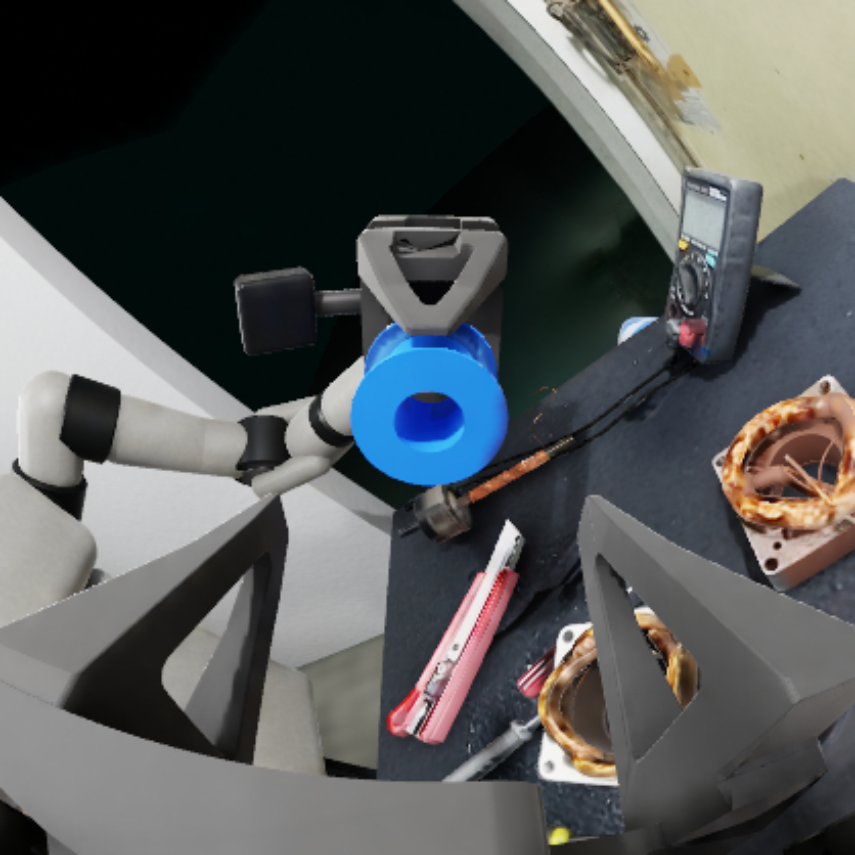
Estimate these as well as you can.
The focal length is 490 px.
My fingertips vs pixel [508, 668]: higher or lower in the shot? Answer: higher
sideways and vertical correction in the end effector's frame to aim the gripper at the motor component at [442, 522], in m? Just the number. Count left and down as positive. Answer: [-0.003, 0.177]
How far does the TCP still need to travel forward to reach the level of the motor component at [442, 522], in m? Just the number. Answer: 0.188
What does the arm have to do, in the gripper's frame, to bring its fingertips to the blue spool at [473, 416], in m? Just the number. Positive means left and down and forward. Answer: [-0.012, -0.003, 0.043]
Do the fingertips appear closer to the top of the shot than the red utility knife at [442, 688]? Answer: yes
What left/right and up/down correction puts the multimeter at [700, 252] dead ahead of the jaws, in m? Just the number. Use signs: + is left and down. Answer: [-0.164, -0.033]
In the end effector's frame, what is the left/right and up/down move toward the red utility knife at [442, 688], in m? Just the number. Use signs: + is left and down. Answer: [-0.001, 0.222]
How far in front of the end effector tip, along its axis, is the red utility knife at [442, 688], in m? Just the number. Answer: 0.070
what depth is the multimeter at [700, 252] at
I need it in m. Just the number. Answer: 0.270
